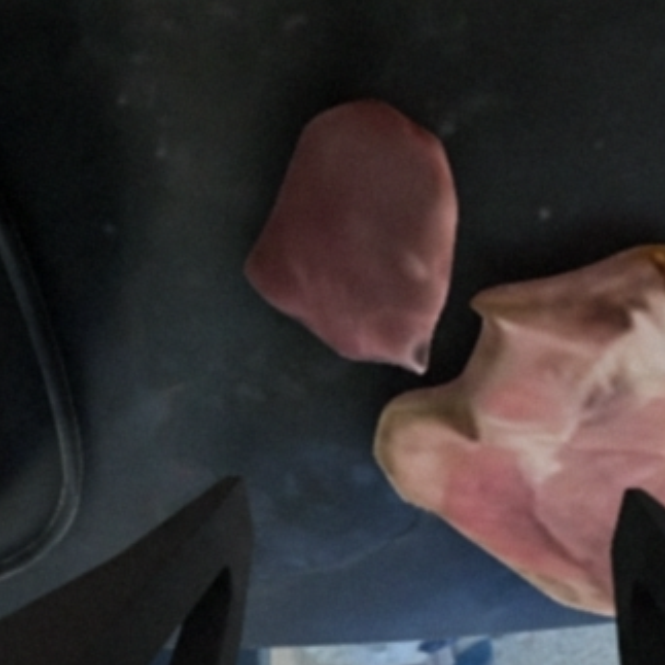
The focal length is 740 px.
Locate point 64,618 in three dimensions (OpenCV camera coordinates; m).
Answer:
(-0.028, 0.028, 0.067)

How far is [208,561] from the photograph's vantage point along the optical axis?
96mm

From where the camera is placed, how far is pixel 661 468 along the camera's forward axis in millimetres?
168

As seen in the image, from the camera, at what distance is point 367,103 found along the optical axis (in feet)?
0.484

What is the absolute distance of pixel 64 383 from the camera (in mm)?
209

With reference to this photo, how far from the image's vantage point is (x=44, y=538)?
10.05 inches

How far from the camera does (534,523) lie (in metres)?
0.200

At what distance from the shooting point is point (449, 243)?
143mm

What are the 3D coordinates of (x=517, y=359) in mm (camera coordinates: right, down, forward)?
(43, 6, 171)

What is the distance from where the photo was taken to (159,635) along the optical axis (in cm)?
7.8
